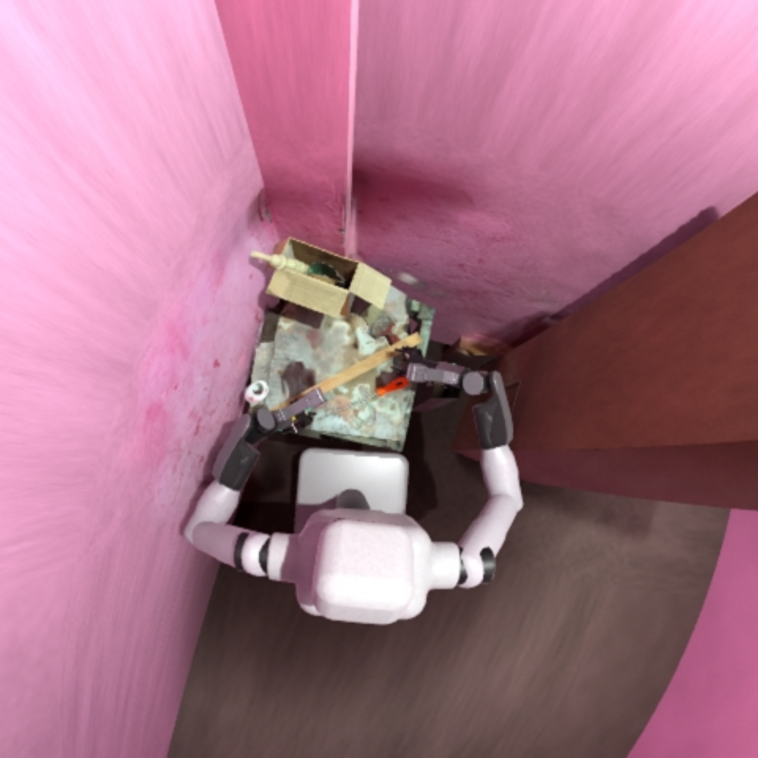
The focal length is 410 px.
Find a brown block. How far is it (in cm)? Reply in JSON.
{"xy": [461, 356], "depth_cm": 179.2}
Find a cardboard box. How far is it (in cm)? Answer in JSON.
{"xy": [285, 285], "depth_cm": 110.1}
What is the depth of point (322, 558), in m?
0.549
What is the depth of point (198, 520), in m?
0.953
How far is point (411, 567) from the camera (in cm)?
54.7
